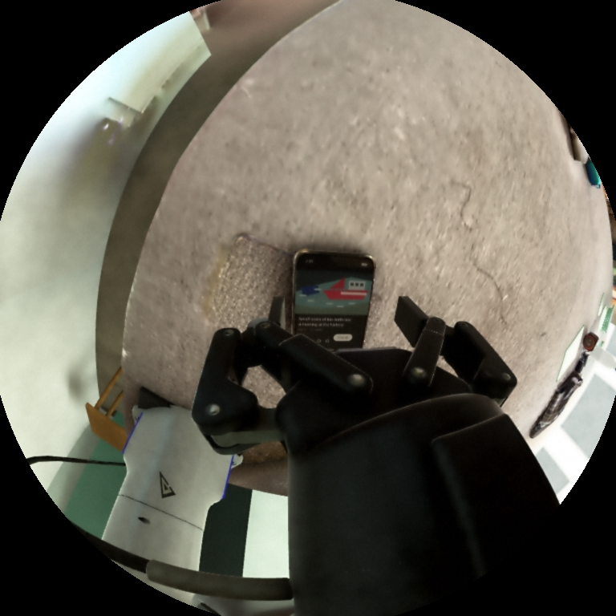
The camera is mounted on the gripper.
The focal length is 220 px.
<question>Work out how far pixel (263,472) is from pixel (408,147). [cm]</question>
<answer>49.8 cm</answer>
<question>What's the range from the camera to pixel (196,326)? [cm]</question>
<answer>20.3 cm</answer>
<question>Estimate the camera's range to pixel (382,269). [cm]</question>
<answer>19.7 cm</answer>
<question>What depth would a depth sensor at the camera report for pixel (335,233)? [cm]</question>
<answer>18.2 cm</answer>
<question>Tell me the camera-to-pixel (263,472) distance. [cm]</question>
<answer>30.7 cm</answer>
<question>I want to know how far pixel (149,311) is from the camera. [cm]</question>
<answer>19.3 cm</answer>
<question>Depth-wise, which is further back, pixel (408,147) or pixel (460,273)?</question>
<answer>pixel (460,273)</answer>
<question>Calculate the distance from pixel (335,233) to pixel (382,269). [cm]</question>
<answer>5.6 cm</answer>
